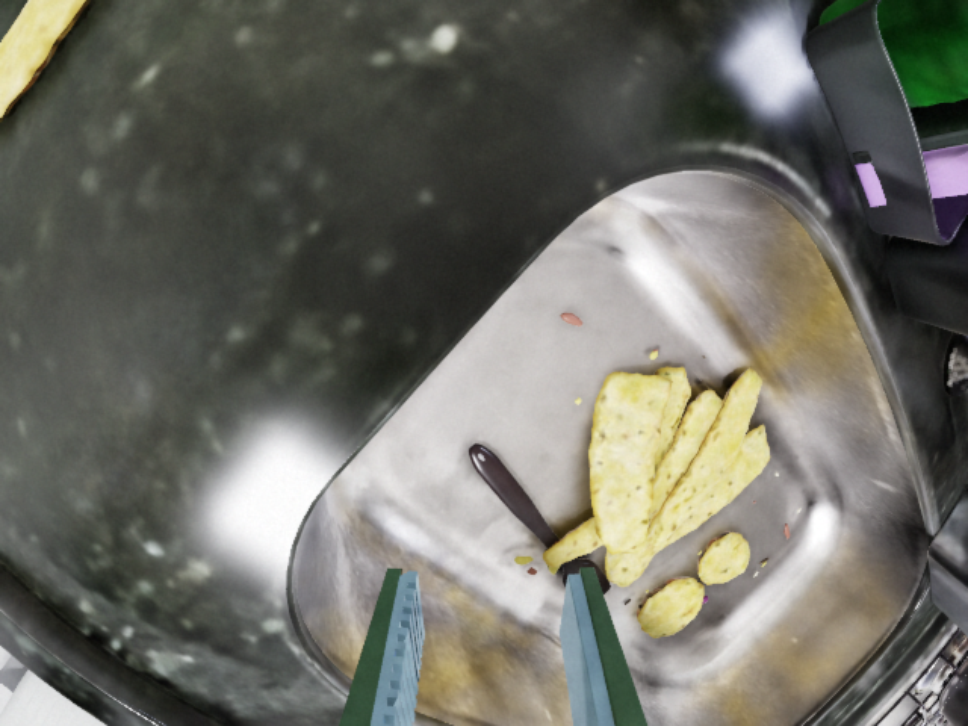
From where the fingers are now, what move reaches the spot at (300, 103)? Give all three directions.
Left: 60 millimeters, up: 129 millimeters and forward: 67 millimeters
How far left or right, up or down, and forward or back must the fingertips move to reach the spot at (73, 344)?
Left: 152 millimeters, up: 56 millimeters and forward: 44 millimeters
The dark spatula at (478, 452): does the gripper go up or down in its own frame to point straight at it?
Down
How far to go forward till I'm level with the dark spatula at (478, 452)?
229 millimeters
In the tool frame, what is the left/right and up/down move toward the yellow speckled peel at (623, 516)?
Right: 112 millimeters and down: 145 millimeters
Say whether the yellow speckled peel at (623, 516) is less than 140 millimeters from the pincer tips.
Nope
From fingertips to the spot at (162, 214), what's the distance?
156 millimeters
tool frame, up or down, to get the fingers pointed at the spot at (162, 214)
Up
